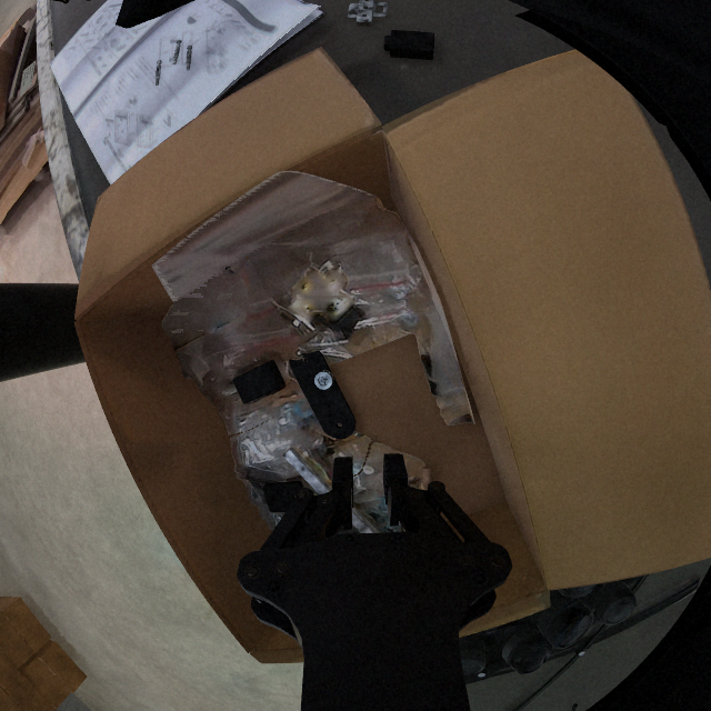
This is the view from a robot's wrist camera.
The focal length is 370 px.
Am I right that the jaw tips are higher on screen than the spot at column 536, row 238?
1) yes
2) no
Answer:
2
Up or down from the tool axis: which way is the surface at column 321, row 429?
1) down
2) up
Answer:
1
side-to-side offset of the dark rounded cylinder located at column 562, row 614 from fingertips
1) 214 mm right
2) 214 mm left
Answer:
1
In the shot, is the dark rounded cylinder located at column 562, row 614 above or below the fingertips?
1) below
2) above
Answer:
1
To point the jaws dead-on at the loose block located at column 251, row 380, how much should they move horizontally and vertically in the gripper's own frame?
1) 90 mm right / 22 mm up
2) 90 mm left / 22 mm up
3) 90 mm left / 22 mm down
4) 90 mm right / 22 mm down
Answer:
3
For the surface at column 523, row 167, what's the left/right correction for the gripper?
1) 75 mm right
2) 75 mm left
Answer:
1
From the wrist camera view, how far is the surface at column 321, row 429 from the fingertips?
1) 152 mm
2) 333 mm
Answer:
1
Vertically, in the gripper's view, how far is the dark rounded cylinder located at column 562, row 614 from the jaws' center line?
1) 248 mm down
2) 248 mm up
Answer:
1
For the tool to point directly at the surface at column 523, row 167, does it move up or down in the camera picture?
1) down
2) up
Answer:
2
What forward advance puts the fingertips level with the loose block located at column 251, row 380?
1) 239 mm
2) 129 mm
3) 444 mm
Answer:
2
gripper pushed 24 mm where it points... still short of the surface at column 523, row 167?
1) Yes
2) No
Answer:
1
